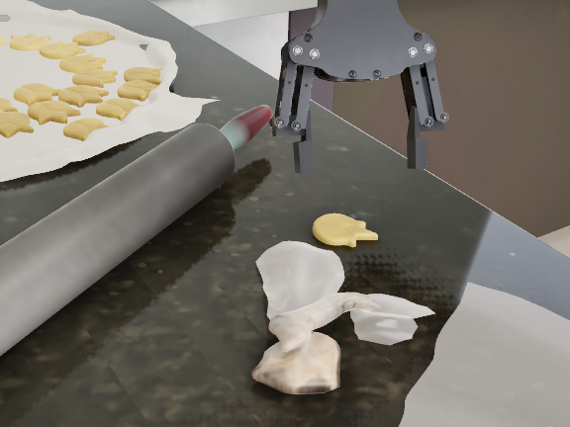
(1) Camera-wise, the surface at (x=549, y=14) or the grey rolling pin located at (x=9, y=281), which is closer?
Options: the grey rolling pin located at (x=9, y=281) | the surface at (x=549, y=14)
Solution: the grey rolling pin located at (x=9, y=281)
(2) Distance of the grey rolling pin located at (x=9, y=281) relative to the small knotted bag located at (x=293, y=298)?
Options: 15.8 cm | 8.1 cm
Solution: 15.8 cm
(3) camera-to-tulip cookie located at (x=352, y=231) minus camera-to-small knotted bag located at (x=293, y=298)?
Options: 8.6 cm | 4.3 cm
Solution: 8.6 cm
(4) Tell me which of the surface at (x=304, y=331) and the surface at (x=434, y=149) is more distant from the lens.
Options: the surface at (x=304, y=331) | the surface at (x=434, y=149)
Solution: the surface at (x=434, y=149)
(5) More than 26 cm between the camera and the surface at (x=283, y=390)?
Options: No | Yes
Solution: Yes
(6) Compared with the surface at (x=14, y=35), is the surface at (x=564, y=173) farther from the camera?
Options: No | Yes
Solution: Yes
(7) Give the depth of the surface at (x=506, y=105) relative to the camera.
Options: 175.3 cm | 648.8 cm | 271.1 cm | 419.4 cm
Solution: 175.3 cm
(8) Let me check the distance from the surface at (x=14, y=35) to the tulip cookie located at (x=352, y=231).
Options: 51.3 cm | 74.9 cm | 35.2 cm | 24.1 cm
Solution: 51.3 cm
